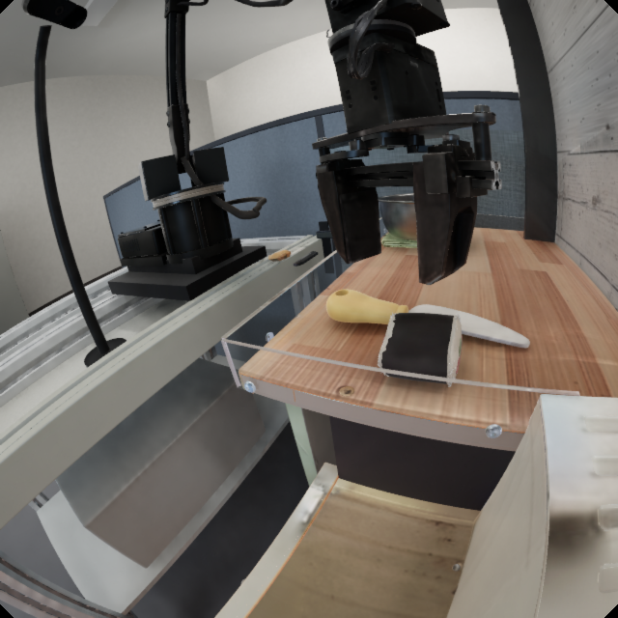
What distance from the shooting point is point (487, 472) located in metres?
0.109

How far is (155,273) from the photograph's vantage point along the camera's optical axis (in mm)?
356

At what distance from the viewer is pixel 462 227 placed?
0.107 metres

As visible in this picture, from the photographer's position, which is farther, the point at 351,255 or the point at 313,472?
the point at 313,472

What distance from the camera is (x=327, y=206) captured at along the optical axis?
0.461ft

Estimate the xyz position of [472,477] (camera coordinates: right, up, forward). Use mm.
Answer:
(82, -84, 114)

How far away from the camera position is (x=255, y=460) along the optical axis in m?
0.469

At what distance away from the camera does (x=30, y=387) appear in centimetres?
23.8

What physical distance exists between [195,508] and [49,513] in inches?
13.94

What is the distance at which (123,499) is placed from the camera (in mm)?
258

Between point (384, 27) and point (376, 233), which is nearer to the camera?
point (384, 27)

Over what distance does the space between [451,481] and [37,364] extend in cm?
44.4

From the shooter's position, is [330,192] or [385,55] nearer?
[385,55]

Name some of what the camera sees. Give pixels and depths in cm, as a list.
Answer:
- toy knife [346,300]: 18.0 cm

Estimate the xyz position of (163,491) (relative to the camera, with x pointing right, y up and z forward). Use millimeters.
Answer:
(-200, -251, 316)

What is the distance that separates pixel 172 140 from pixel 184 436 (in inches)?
15.15

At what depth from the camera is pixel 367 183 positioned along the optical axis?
0.124 meters

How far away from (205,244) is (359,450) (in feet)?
0.894
